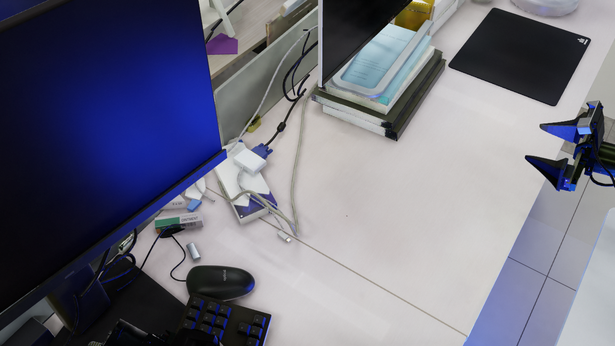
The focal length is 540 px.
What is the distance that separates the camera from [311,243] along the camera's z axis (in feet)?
3.254

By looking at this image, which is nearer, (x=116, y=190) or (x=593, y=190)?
(x=116, y=190)

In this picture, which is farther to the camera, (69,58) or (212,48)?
(212,48)

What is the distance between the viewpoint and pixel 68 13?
49.5 cm

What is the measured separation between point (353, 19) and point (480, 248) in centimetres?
47.9

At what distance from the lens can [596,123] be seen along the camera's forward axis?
90.2cm

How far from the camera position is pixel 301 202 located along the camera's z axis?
1053 mm

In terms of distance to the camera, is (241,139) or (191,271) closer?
(191,271)

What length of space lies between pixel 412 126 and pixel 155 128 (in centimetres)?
67.9

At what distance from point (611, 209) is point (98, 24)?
3.244 ft

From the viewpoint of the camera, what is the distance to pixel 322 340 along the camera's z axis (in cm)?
87.1

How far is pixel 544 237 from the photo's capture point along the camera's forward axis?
6.266 ft

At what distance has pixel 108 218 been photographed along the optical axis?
2.235 ft

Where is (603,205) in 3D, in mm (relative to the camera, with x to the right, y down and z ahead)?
(1094, 122, 2003)

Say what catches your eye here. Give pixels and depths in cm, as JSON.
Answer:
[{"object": "black cable", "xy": [109, 279], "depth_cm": 87.7}, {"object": "monitor", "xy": [349, 19], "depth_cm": 98.6}, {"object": "black computer mouse", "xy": [205, 279], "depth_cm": 90.2}, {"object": "black book", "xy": [390, 122], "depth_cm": 113.7}]

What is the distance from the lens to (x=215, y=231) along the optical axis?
3.301ft

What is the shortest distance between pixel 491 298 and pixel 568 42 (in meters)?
0.827

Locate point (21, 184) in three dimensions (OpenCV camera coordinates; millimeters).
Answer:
(-292, 12, 555)
